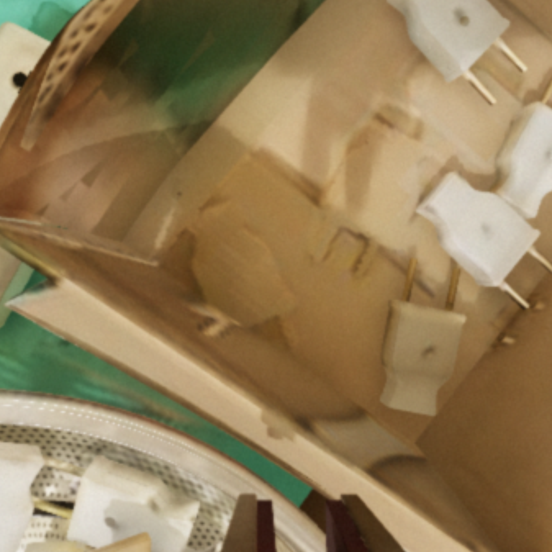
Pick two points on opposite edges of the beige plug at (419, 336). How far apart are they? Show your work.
Real size ≈ 2.9 cm
Opposite edges: (385, 329), (458, 345)
Apparent size = √((458 − 385)² + (345 − 329)²) = 75 px
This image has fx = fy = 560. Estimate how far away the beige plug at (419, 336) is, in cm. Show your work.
Depth = focal length × real size / apparent size = 560 × 2.9 / 75 = 21.7 cm
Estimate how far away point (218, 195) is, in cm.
22.4
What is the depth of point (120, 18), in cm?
12.9
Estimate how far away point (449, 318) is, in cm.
22.1
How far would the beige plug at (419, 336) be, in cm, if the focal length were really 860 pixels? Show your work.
Depth = focal length × real size / apparent size = 860 × 2.9 / 75 = 33.3 cm
